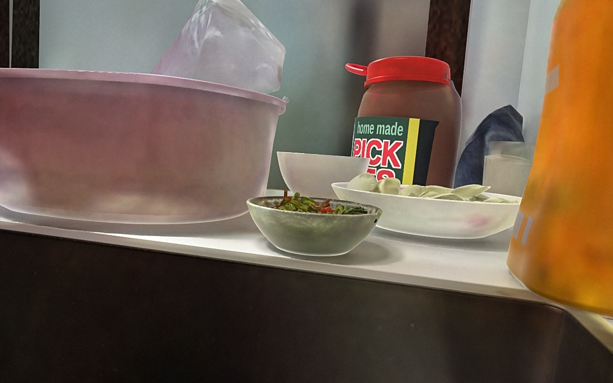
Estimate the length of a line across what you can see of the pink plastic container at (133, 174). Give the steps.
Physical span ~ 10.7 cm
Edges: (135, 223), (143, 73)
Span in the image = sqrt((143 - 135)**2 + (223 - 73)**2) = 150 px
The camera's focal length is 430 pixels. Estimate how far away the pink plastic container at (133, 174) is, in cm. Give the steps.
Depth = focal length * physical span / span in the image = 430 * 10.7 / 150 = 30.7 cm
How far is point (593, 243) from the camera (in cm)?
20.9
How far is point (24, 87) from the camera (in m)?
0.309
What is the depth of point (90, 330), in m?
0.283
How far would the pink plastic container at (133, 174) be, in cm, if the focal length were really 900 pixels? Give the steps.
Depth = focal length * physical span / span in the image = 900 * 10.7 / 150 = 64.2 cm
